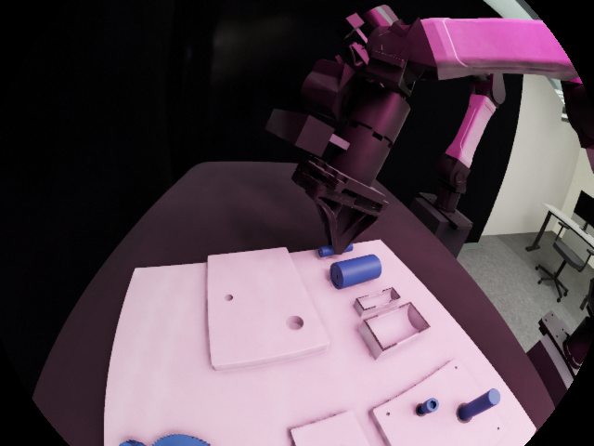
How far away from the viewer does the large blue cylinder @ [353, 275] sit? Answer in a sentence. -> It's roughly 0.238 meters from the lens.
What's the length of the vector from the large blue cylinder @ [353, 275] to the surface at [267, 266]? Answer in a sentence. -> It's about 0.101 meters.
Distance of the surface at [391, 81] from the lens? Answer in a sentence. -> Its depth is about 0.159 meters.
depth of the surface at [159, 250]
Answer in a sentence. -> It's about 0.289 meters away.
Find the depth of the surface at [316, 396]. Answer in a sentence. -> I'd say 0.141 meters.
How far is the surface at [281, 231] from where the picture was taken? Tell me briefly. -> Depth: 0.364 meters.
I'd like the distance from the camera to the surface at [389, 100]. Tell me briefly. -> About 0.183 meters.
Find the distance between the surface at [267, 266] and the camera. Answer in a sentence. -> The camera is 0.259 meters from the surface at [267, 266].
